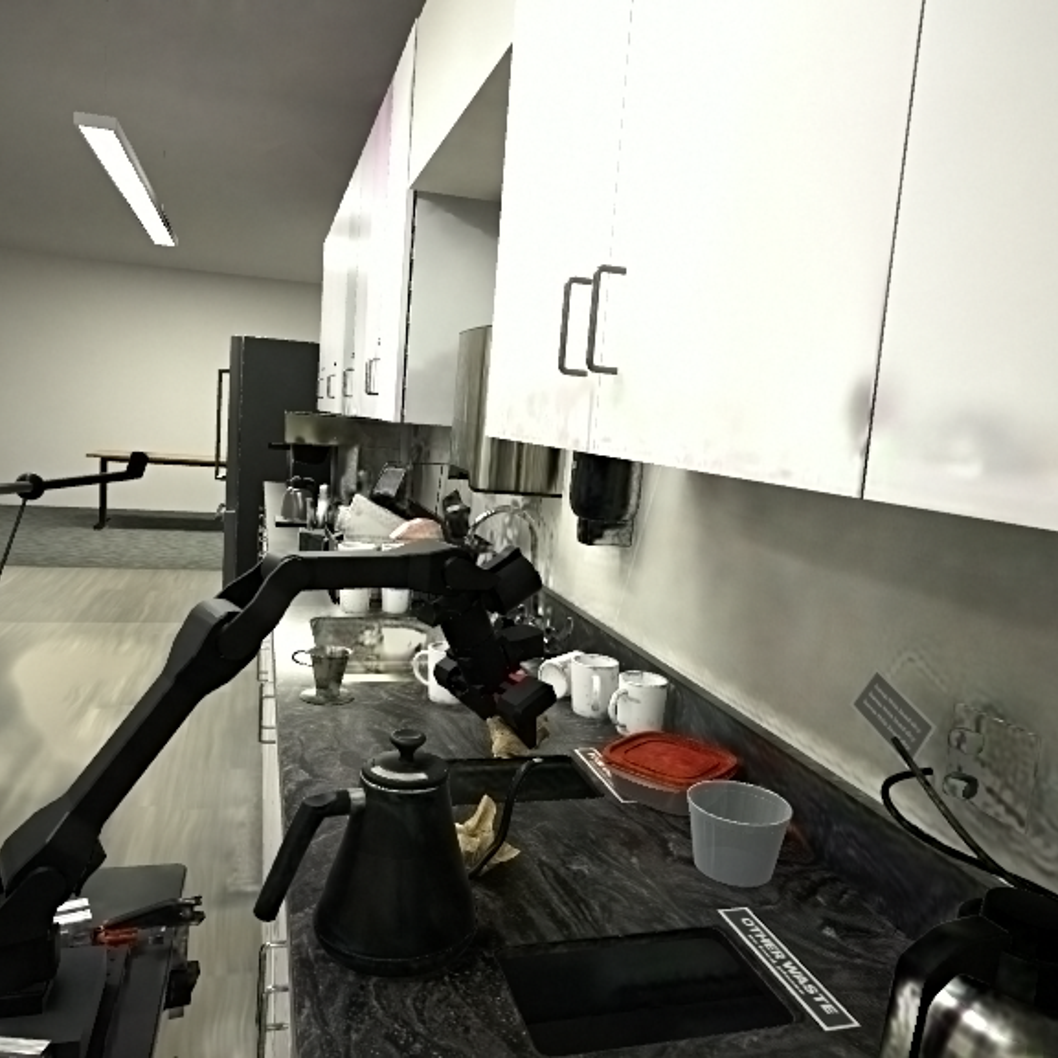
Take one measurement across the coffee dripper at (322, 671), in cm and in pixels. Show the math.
Actual span ≈ 10.2 cm
Edge pixels: (320, 646), (325, 705)
Span in pixels = √((325 − 320)² + (705 − 646)²) = 59 px
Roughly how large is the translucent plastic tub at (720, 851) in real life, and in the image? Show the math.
Actual span ≈ 10.0 cm
Edge pixels: (690, 818), (780, 847)
Span in pixels = √((780 − 690)² + (847 − 818)²) = 95 px
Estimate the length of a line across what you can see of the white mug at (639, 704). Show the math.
Actual span ≈ 9.0 cm
Edge pixels: (609, 700), (664, 708)
Span in pixels = √((664 − 609)² + (708 − 700)²) = 56 px
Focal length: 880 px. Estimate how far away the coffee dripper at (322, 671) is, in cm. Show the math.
Distance from the camera = focal length × actual span / span in pixels = 880 × 10.2 / 59 = 152.1 cm
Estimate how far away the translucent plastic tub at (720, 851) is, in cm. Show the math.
Distance from the camera = focal length × actual span / span in pixels = 880 × 10.0 / 95 = 92.6 cm
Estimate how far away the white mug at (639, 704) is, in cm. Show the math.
Distance from the camera = focal length × actual span / span in pixels = 880 × 9.0 / 56 = 141.4 cm
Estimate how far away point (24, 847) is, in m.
0.783
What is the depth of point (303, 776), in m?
1.158
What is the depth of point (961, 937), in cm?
58.0
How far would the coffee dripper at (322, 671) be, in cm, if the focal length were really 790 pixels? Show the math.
Distance from the camera = focal length × actual span / span in pixels = 790 × 10.2 / 59 = 136.6 cm
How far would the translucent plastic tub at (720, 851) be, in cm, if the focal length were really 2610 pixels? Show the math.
Distance from the camera = focal length × actual span / span in pixels = 2610 × 10.0 / 95 = 274.7 cm
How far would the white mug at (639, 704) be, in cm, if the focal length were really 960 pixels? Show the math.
Distance from the camera = focal length × actual span / span in pixels = 960 × 9.0 / 56 = 154.3 cm
